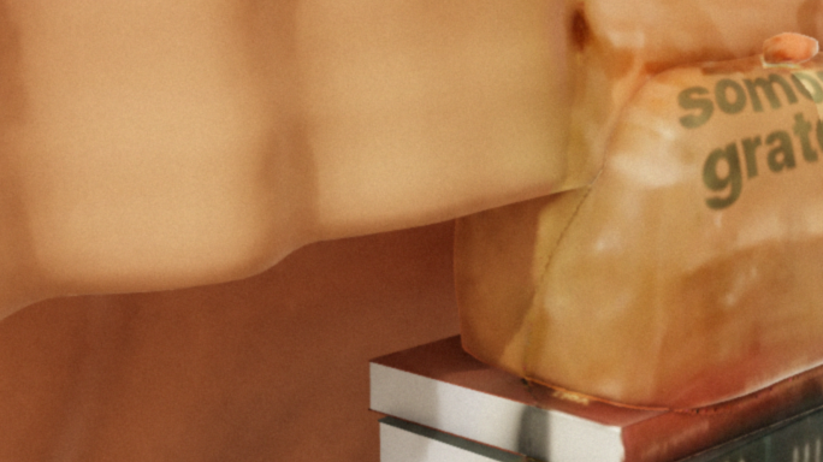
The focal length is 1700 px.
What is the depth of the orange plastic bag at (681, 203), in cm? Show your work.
Real size: about 16.3 cm
Opposite edges: (645, 84), (741, 395)
Apparent size = sqrt((741 - 645)^2 + (395 - 84)^2) = 325 px
Depth = focal length * real size / apparent size = 1700 * 16.3 / 325 = 85.3 cm
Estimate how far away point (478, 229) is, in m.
0.894
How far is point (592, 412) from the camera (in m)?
0.843
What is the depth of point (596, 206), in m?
0.826
